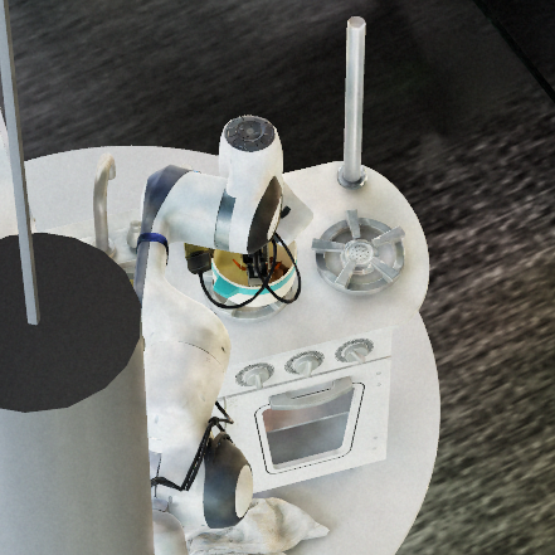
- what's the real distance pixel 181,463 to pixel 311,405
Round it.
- 0.6 metres
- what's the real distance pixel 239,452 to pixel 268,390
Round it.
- 0.5 metres
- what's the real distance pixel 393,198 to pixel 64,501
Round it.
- 2.1 metres
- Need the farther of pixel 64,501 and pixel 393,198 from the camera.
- pixel 393,198
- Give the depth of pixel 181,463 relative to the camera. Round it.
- 3.9 metres
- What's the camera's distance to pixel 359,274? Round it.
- 4.5 metres
